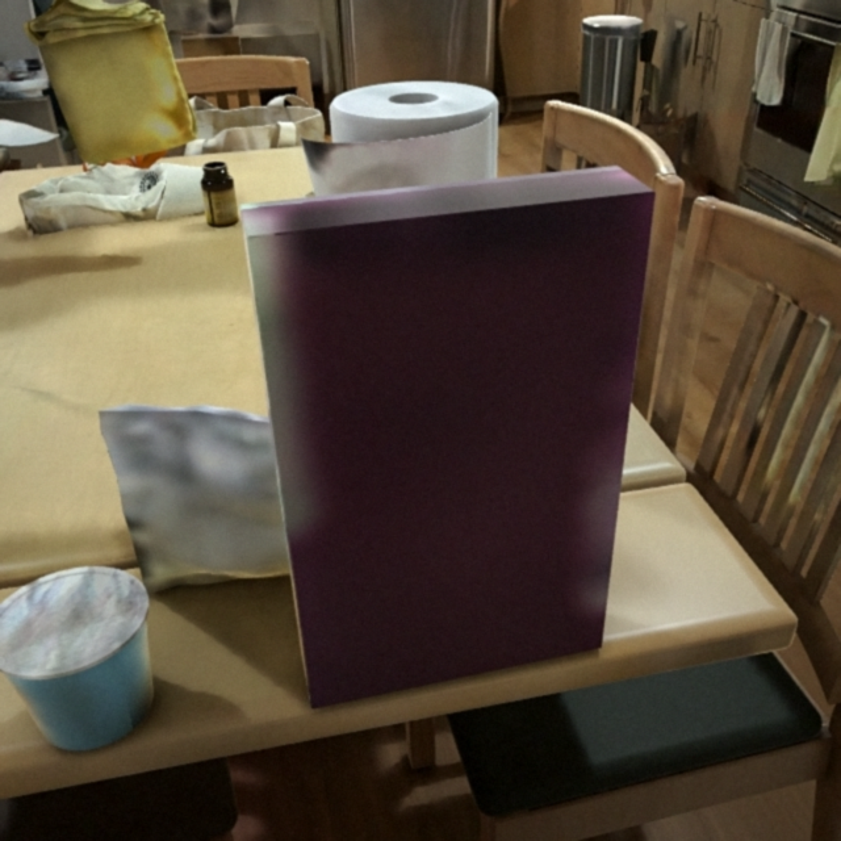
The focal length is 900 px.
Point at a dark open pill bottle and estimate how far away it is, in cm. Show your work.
Location: (217, 191)
Edge pixels: (213, 161), (224, 227)
Size in pixels = √((224 − 213)² + (227 − 161)²) = 67 px
Physical size ≈ 9.4 cm
Depth = focal length × physical size ÷ size in pixels = 900 × 9.4 ÷ 67 = 126.3 cm
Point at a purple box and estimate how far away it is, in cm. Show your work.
Location: (482, 522)
Edge pixels: (274, 456), (630, 407)
Size in pixels = √((630 − 274)² + (456 − 407)²) = 359 px
Physical size ≈ 20.2 cm
Depth = focal length × physical size ÷ size in pixels = 900 × 20.2 ÷ 359 = 50.6 cm
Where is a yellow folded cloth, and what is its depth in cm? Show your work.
Location: (111, 118)
Edge pixels: (55, 92), (173, 55)
Size in pixels = √((173 − 55)² + (92 − 55)²) = 124 px
Physical size ≈ 16.3 cm
Depth = focal length × physical size ÷ size in pixels = 900 × 16.3 ÷ 124 = 118.3 cm
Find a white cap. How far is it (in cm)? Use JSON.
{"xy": [120, 200], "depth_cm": 134.1}
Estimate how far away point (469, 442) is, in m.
0.50
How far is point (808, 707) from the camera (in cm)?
92.7
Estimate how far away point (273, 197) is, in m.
1.43
